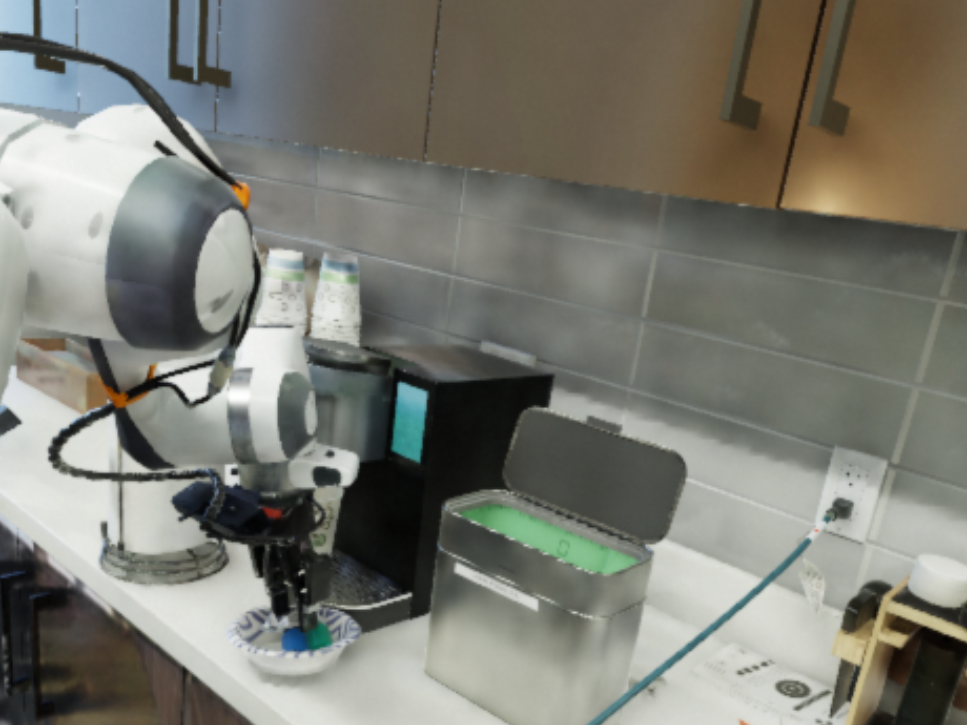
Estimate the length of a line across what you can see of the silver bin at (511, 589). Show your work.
Physical span ~ 35.9 cm
Edges: (501, 718), (586, 416)
Apparent span = sqrt((586 - 501)**2 + (718 - 416)**2) = 314 px
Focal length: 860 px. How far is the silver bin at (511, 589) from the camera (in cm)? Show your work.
Distance from the camera = focal length * physical span / apparent span = 860 * 35.9 / 314 = 98.3 cm
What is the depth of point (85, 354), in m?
1.944
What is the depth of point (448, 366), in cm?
115.7
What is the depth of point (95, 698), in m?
1.250
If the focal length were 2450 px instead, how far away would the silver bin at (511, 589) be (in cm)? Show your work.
Distance from the camera = focal length * physical span / apparent span = 2450 * 35.9 / 314 = 280.1 cm
